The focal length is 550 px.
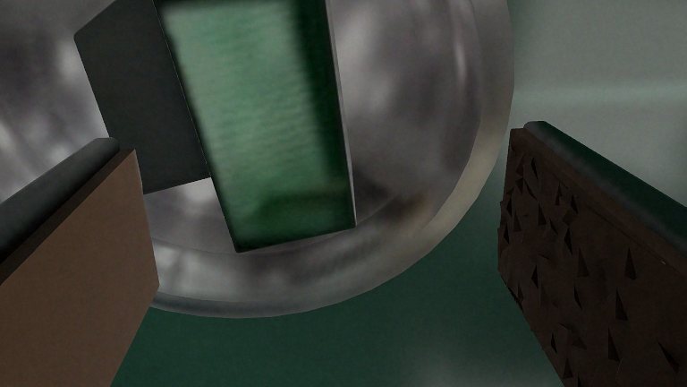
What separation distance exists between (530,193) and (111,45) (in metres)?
0.16

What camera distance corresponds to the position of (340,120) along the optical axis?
168 millimetres

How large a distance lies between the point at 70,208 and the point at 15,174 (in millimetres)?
163

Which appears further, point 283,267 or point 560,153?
point 283,267

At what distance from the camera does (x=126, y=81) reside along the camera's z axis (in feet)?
0.64

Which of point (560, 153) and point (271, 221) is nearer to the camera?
point (560, 153)

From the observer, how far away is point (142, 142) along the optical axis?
210 millimetres

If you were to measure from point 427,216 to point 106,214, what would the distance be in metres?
0.15

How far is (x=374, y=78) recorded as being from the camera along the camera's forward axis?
20.5cm

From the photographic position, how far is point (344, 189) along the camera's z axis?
18.3 centimetres

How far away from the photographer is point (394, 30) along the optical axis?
0.19 metres

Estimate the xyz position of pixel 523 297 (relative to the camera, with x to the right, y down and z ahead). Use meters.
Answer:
(0.027, 0.015, 0.082)

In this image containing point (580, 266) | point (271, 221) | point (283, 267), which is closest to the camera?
point (580, 266)

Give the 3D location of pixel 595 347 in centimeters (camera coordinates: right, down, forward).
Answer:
(2.7, 1.7, 6.0)

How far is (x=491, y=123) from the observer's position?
181mm

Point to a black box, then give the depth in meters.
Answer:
(264,145), 0.172 meters

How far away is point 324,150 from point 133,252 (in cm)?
9.9

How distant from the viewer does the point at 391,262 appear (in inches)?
8.54
